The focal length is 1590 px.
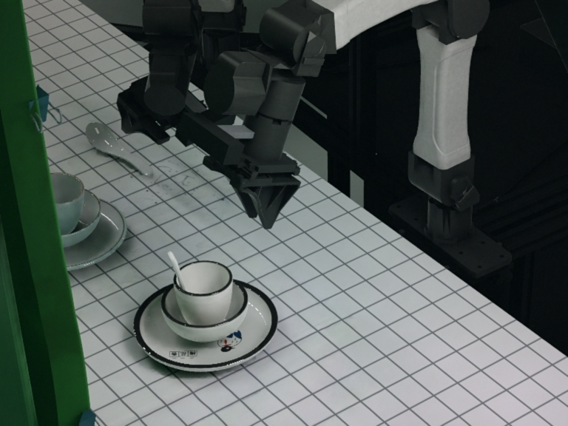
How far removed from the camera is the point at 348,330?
2.096 metres

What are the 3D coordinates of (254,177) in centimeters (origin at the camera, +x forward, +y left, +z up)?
(189.5, 3.5, 4.2)

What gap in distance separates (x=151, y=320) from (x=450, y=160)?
453mm

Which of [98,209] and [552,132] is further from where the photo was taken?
[552,132]

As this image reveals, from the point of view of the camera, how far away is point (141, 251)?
225.0 centimetres

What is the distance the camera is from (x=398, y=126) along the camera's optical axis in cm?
257.9

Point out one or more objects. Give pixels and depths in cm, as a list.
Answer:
- white spoon (97, 131): 247.3 cm

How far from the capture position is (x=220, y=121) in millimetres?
2231

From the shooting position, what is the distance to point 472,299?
2.142m

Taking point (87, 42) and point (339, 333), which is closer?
point (339, 333)

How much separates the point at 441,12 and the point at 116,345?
0.602 metres

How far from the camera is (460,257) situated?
2206 mm

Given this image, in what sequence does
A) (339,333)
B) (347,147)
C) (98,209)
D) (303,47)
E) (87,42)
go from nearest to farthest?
(303,47) < (339,333) < (98,209) < (347,147) < (87,42)

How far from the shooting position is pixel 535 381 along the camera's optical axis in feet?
6.577

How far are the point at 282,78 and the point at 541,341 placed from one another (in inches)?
19.92

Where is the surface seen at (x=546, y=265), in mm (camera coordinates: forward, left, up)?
(2607, -430, -85)

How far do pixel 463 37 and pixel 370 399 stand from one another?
1.547 feet

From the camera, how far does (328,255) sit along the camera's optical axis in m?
2.231
